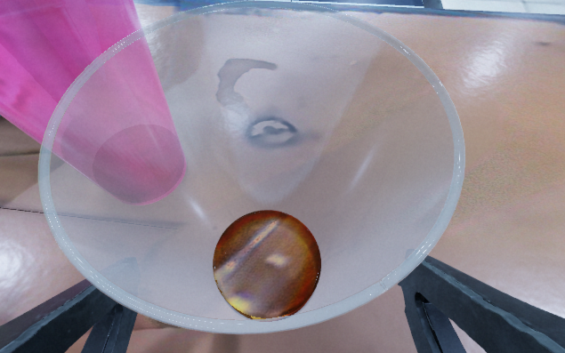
The surface at <476, 280> and the clear cup at pixel <339, 167>: distance? Give it in centimetres.

5.8cm.

Please tell me the depth of the clear cup at pixel <339, 167> as seen from the camera. Give it in centimetres.

11.6cm.

What is the distance between the surface at <17, 330> and the surface at <70, 337>, measured point to point? Give it in centimetres.

1.1cm.

Would you say the surface at <447, 275> lies more than 4.9cm from where the camera is?

Yes.

Estimate how far from the lens the surface at <63, 324> is. Give it in centimetres.

5.9cm.

At what distance from the camera does the surface at <476, 280> appear? Give it in centimetres.

7.2cm.

From this vantage point, how far off is the surface at <17, 330>? Give it in centimetres.

5.3cm.

What's the depth to the surface at <70, 337>? Give it in centimetres.

6.1cm.

